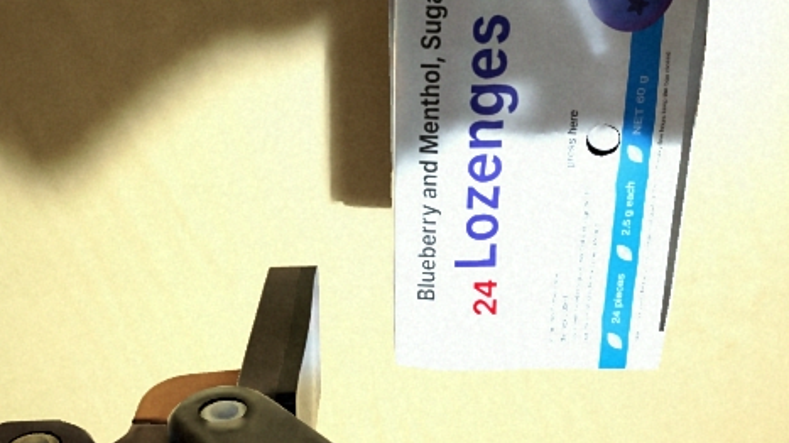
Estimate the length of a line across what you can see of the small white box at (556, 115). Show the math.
Actual size ≈ 6.8 cm
Endpoints: (393, 113), (695, 117)
Size in pixels = √((695 - 393)² + (117 - 113)²) = 302 px
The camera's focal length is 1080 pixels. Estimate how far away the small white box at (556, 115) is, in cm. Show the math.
Depth = focal length × actual size / size in pixels = 1080 × 6.8 / 302 = 24.3 cm
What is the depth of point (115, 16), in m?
0.315
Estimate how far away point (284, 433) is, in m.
0.109
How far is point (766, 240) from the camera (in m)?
0.345
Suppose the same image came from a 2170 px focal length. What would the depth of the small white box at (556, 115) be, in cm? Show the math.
Depth = focal length × actual size / size in pixels = 2170 × 6.8 / 302 = 48.9 cm
